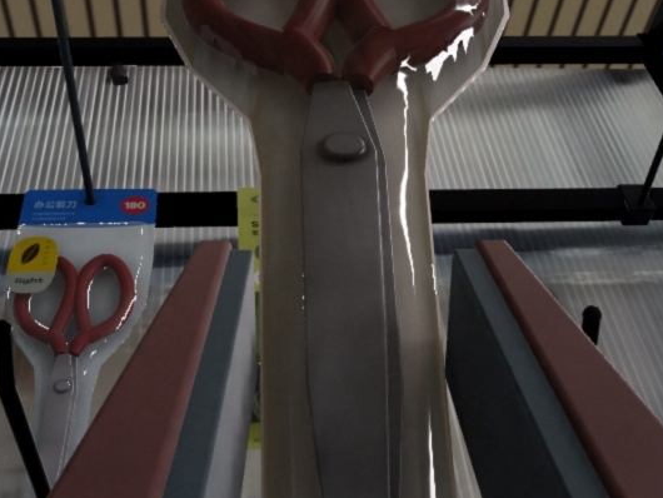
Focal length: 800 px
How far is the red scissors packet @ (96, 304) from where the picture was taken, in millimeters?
433 mm
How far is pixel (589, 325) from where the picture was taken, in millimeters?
242 mm
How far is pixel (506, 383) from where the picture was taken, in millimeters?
77 mm
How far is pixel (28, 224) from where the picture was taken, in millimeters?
483 mm
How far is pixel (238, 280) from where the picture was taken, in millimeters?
95 mm
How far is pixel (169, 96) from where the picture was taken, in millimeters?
696 mm
